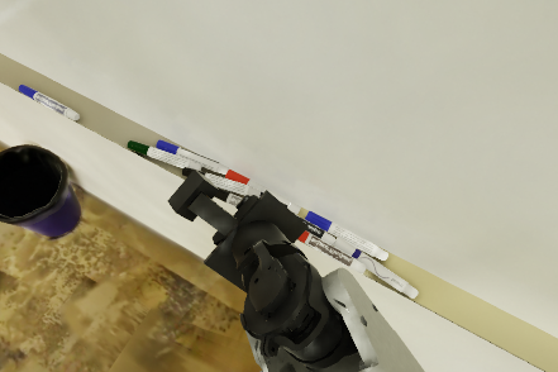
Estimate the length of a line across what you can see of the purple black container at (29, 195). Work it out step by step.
Real size ≈ 30.0 cm
Edge pixels: (16, 226), (38, 146)
Apparent size = sqrt((38 - 16)^2 + (226 - 146)^2) = 83 px
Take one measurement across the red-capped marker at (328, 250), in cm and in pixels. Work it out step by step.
Real size ≈ 9.7 cm
Edge pixels: (307, 238), (365, 270)
Apparent size = sqrt((365 - 307)^2 + (270 - 238)^2) = 66 px
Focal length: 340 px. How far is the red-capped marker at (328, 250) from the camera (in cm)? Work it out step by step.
Depth = focal length * real size / apparent size = 340 * 9.7 / 66 = 50.0 cm
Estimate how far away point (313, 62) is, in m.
0.335
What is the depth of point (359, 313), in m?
0.216
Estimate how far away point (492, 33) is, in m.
0.240
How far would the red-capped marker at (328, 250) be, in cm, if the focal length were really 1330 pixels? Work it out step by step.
Depth = focal length * real size / apparent size = 1330 * 9.7 / 66 = 195.5 cm
